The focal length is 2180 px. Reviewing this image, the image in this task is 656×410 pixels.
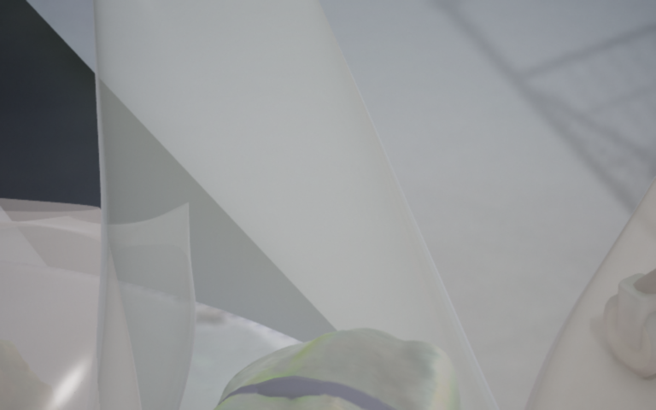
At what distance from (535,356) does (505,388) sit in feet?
0.231

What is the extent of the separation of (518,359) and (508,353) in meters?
0.015

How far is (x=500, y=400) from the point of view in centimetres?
244.4

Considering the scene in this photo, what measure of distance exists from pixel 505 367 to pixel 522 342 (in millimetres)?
53

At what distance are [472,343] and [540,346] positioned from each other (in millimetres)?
78

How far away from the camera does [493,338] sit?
2.541 m

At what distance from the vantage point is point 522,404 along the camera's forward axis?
2.437m

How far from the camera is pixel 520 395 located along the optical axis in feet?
8.043

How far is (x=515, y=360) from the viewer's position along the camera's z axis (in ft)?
8.218

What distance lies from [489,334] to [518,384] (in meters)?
0.100

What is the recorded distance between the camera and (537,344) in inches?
99.63

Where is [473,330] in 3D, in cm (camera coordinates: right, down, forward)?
(17.1, 14.8, 255.4)

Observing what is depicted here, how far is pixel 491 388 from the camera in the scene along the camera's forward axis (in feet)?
8.079

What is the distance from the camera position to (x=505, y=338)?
2.541 m

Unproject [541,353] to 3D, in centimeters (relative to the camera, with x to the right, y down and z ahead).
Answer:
(24.7, 17.1, 251.7)

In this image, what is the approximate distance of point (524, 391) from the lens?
245.7 centimetres

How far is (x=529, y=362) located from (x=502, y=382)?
4.9 centimetres

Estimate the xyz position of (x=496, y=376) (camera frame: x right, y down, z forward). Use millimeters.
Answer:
(192, 195, 2481)
